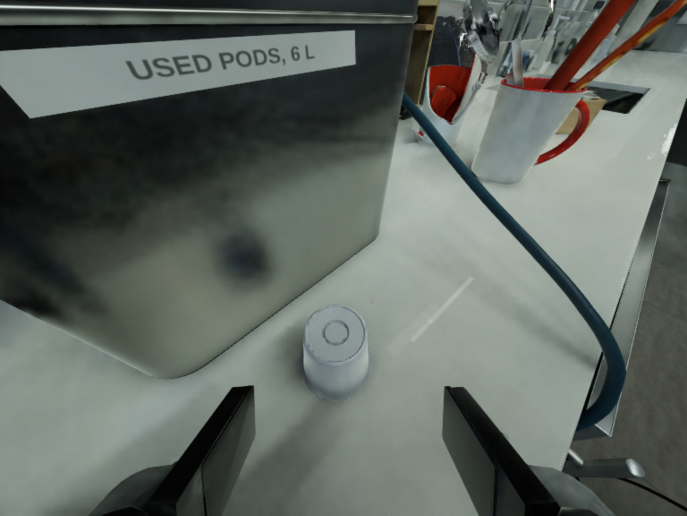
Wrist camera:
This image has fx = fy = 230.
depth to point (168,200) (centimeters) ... 9
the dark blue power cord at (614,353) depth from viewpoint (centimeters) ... 15
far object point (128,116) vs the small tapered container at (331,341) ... small tapered container at (331,341)
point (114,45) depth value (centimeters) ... 6
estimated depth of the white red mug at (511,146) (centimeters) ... 30
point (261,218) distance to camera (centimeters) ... 12
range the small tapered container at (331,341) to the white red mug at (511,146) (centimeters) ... 34
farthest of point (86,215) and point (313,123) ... point (313,123)
